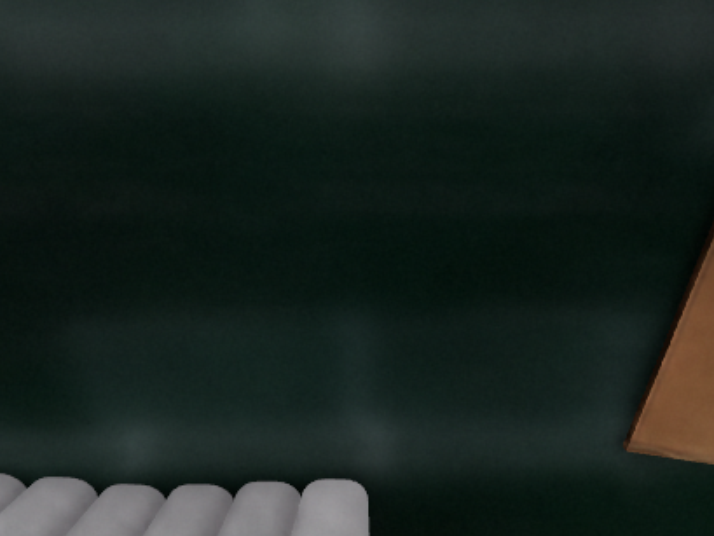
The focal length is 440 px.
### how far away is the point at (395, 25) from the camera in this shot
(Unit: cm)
13.1 centimetres

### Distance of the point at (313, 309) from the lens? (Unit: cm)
15.2 centimetres

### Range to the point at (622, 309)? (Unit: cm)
14.3 centimetres

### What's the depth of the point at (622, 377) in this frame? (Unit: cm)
14.8 centimetres

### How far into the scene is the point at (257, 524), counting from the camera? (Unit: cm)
14.8 centimetres

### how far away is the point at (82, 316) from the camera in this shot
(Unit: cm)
16.0 centimetres

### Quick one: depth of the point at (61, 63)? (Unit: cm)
14.1 centimetres

